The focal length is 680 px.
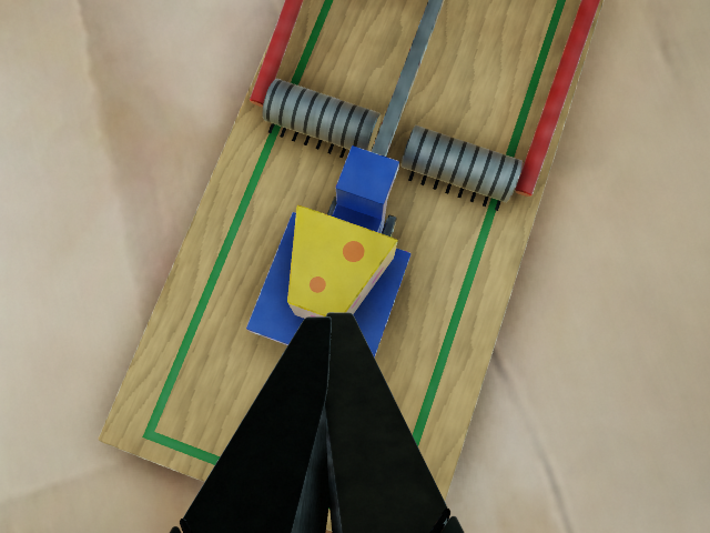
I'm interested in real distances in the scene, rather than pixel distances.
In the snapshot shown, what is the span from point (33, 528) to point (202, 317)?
0.199ft

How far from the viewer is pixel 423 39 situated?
0.143 metres

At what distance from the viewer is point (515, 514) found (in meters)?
0.153

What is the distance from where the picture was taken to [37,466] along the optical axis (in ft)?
0.510

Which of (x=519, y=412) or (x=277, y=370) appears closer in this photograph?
(x=277, y=370)

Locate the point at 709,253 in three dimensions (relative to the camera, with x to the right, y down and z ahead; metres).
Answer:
(0.086, -0.003, 0.166)

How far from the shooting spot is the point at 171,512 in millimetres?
153

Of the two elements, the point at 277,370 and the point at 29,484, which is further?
the point at 29,484

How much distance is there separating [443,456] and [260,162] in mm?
78

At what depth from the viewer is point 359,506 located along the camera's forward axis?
6.3 cm

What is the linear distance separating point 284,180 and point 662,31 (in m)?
0.108

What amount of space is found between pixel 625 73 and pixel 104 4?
0.138 m

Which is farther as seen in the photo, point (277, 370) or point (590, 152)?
point (590, 152)

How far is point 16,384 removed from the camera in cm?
15.9

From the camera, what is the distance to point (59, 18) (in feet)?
0.592

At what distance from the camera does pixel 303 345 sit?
82mm

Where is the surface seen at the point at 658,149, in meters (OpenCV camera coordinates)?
(0.077, -0.030, 0.172)
